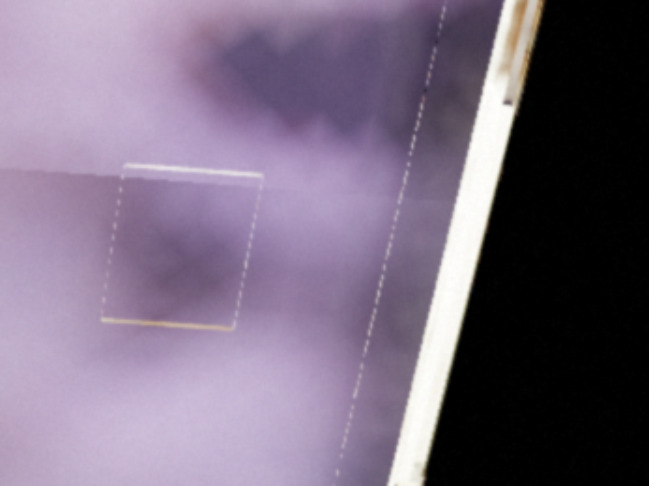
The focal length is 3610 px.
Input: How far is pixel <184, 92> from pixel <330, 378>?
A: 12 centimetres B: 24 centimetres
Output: B
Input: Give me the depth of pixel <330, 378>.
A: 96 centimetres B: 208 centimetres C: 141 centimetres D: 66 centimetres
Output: B
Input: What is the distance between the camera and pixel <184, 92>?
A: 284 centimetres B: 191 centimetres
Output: B
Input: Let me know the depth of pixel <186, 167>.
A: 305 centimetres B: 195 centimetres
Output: B
